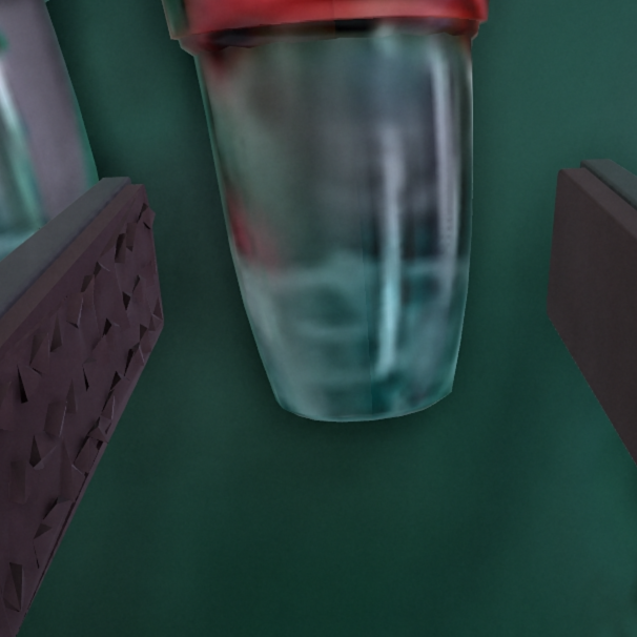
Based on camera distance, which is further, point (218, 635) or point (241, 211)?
point (218, 635)

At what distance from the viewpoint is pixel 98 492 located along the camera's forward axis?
0.13m

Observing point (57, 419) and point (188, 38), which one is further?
point (188, 38)

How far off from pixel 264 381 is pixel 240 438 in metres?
0.01

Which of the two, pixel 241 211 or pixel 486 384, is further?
pixel 486 384

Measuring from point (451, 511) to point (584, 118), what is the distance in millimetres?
68

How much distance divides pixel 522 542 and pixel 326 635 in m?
0.04

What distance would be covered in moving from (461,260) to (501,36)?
40 mm

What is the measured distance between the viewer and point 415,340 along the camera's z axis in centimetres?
10.3

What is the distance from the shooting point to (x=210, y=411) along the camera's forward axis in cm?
13.0

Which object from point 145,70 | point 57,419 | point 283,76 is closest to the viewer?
point 57,419

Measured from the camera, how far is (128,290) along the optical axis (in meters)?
0.09

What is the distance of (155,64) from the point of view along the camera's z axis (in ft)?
0.40

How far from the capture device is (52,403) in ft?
0.21

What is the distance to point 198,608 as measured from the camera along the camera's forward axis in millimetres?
135

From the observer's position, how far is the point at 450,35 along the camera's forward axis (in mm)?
98

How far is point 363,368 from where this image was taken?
0.338 feet

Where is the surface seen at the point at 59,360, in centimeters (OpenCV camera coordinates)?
(-2.2, 0.3, 6.5)

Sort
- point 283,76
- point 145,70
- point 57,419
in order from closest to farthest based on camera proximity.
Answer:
point 57,419, point 283,76, point 145,70

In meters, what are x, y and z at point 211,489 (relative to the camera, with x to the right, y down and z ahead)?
(-0.018, 0.029, 0.132)

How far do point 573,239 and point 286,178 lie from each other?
3.6cm

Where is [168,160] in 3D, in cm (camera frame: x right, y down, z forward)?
(-2.4, -2.5, 12.4)

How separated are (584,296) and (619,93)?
53 mm
